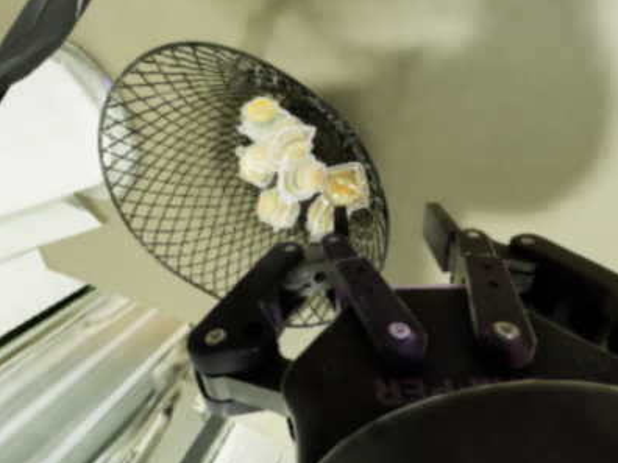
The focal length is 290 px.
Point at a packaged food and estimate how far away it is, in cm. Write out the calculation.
Pixel: (291, 189)
Opposite edges: (278, 181), (321, 176)
Size in the image = sqrt((321 - 278)**2 + (181 - 176)**2) = 43 px
Real size ~ 3.6 cm
Distance = focal length * real size / size in the image = 290 * 3.6 / 43 = 24.3 cm
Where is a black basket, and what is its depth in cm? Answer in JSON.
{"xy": [387, 233], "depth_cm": 15.4}
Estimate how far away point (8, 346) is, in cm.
48.6
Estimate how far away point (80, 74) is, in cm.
29.1
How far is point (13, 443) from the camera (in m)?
0.475
